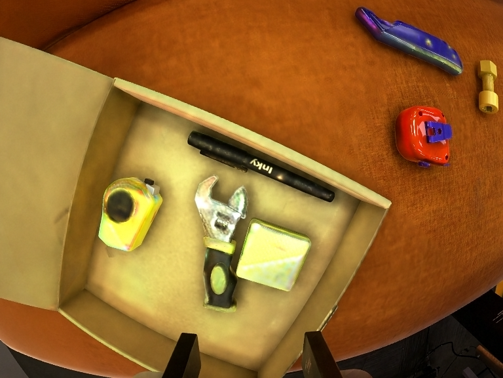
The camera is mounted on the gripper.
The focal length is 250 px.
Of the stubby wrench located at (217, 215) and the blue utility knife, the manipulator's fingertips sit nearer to the stubby wrench.
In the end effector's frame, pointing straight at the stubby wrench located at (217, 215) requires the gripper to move up.
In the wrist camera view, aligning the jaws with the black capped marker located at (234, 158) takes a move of 0.014 metres to the left and 0.096 metres up.
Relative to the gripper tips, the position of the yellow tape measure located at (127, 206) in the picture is higher.
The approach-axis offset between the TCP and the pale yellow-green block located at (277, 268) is 0.104 metres.
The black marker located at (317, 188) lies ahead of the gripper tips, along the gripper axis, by 0.110 metres.
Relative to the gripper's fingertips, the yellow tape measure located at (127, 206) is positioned 0.109 metres to the left, 0.056 metres up and 0.100 metres forward.
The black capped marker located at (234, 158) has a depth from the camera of 0.201 metres.
